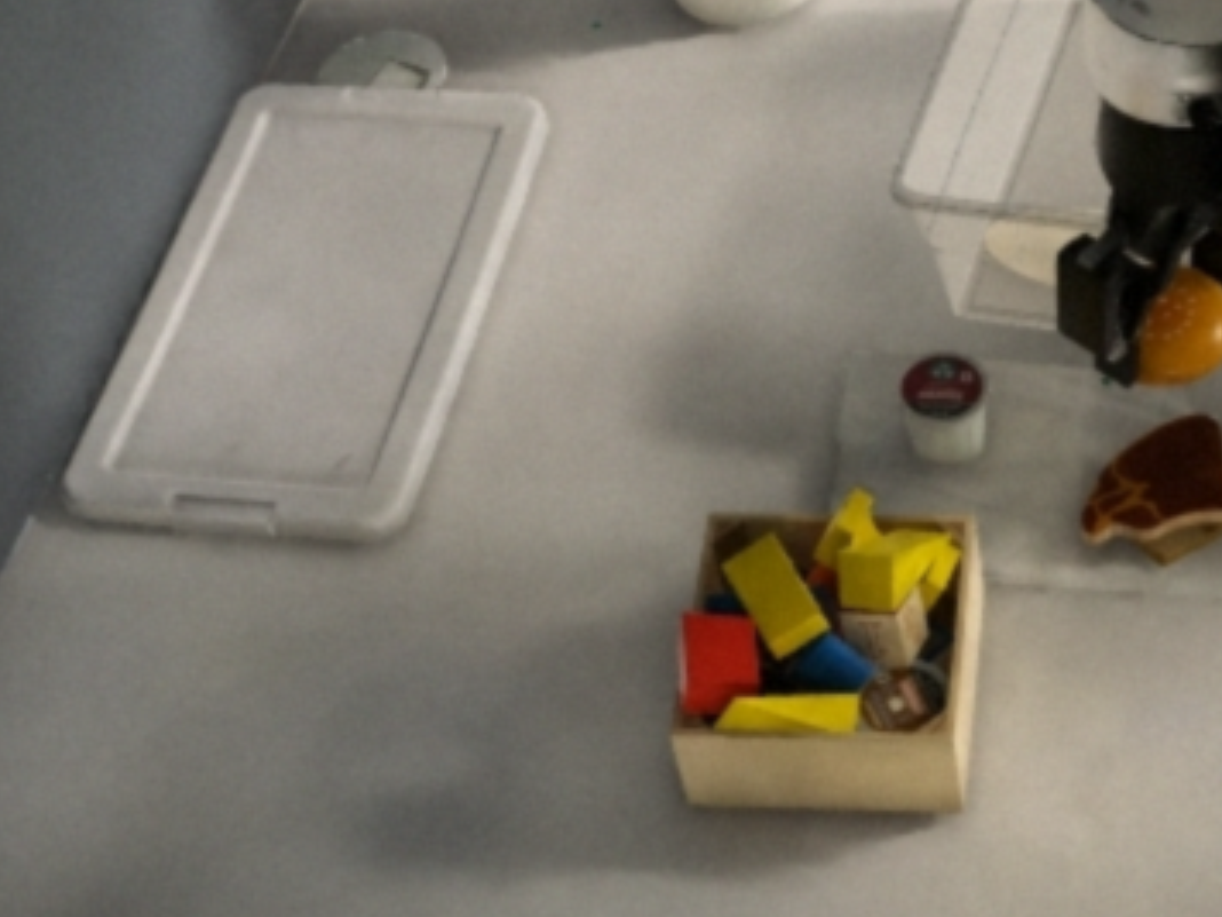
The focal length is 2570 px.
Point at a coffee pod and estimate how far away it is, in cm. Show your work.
Pixel: (955, 410)
Endpoints: (942, 350), (942, 466)
Span in the image = 466 - 350 = 116 px
Physical span ≈ 6.0 cm
Depth = focal length · physical span / span in the image = 2570 · 6.0 / 116 = 132.9 cm
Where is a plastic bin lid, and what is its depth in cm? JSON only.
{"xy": [307, 283], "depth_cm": 148.7}
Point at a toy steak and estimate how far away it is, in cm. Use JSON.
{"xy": [1151, 472], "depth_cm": 129.9}
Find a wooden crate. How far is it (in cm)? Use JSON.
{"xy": [760, 771], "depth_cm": 120.4}
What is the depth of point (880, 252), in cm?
145.5
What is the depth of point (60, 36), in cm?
138.9
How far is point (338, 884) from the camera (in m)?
1.23
